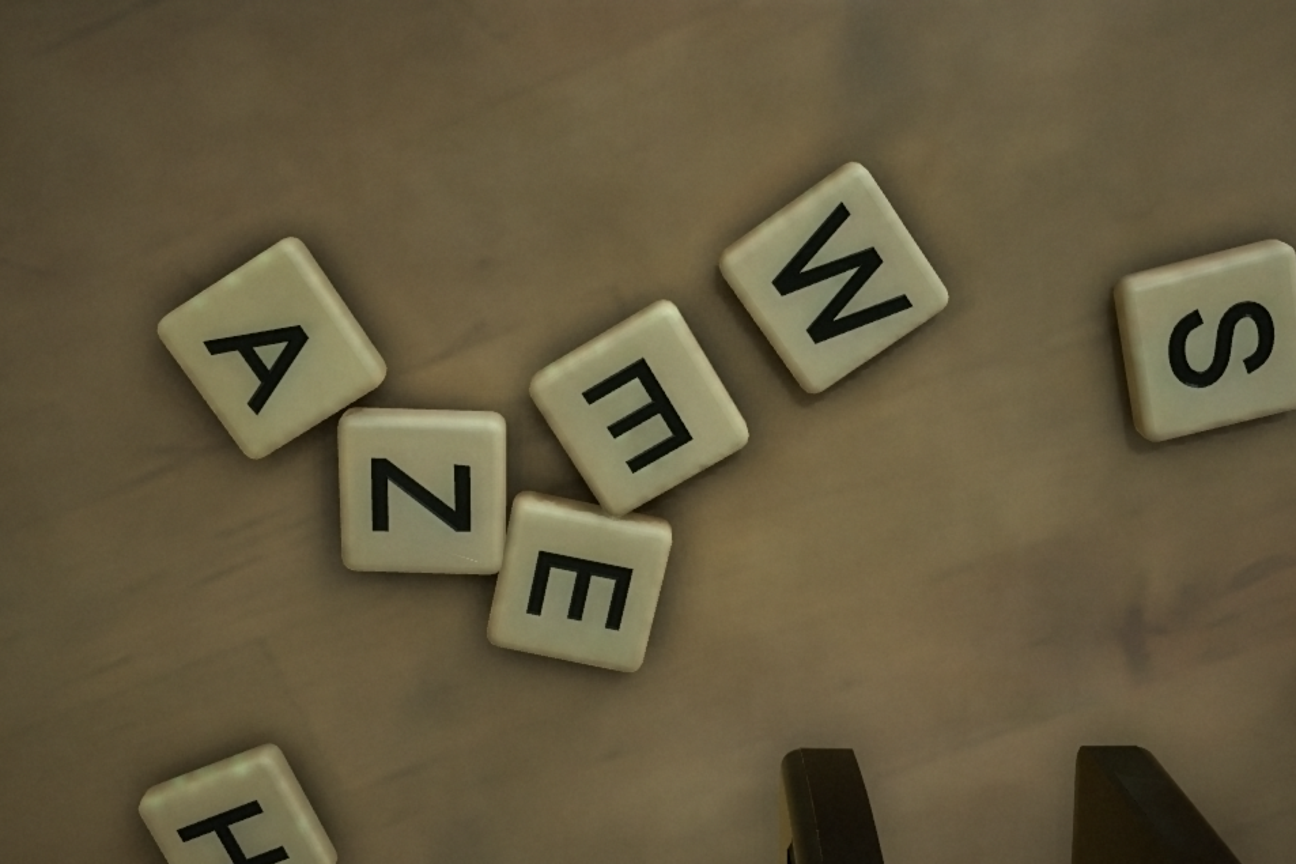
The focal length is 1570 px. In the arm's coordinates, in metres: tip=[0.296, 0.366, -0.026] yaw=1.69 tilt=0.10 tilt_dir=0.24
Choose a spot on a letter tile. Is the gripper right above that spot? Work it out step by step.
Letter tile: pixel (282, 373)
Spot straight below the gripper: (911, 706)
Offset right in the picture ≈ -0.073 m
Offset up in the picture ≈ 0.045 m
Picture right, in the arm's axes = (cos(yaw), sin(yaw)) = (cos(1.69), sin(1.69)) = (-0.119, 0.993)
Picture up, in the arm's axes = (-sin(yaw), cos(yaw)) = (-0.993, -0.119)
Move = offset right × picture right + offset up × picture up = -0.073 × (-0.119, 0.993) + 0.045 × (-0.993, -0.119) = (-0.036, -0.078) m
Target = tip + move = (0.296, 0.366) + (-0.036, -0.078) = (0.260, 0.288) m
Distance to move = √((-0.036)² + (-0.078)²) = 0.086 m
Lined up (within 0.02 m)? 0.086 ≥ 0.02, so no
